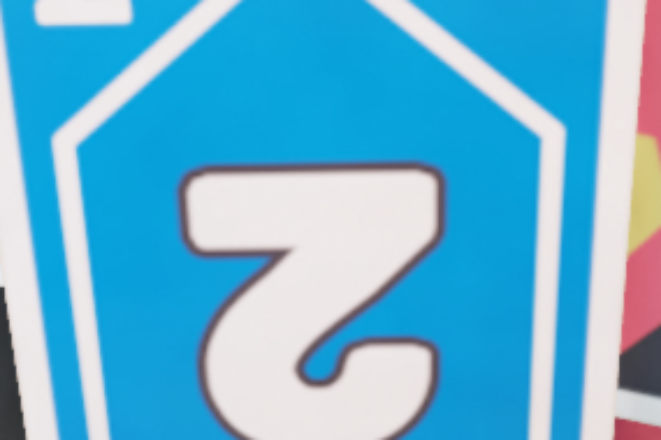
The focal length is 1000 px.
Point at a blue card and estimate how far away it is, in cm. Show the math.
Location: (339, 56)
Opposite edges: (0, 257), (628, 241)
Size in pixels = sqrt((628 - 0)^2 + (257 - 241)^2) = 628 px
Physical size ≈ 5.6 cm
Distance from the camera = focal length * physical size / size in pixels = 1000 * 5.6 / 628 = 8.9 cm
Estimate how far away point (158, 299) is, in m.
0.091
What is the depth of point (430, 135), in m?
0.085
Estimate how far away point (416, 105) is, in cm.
8.5
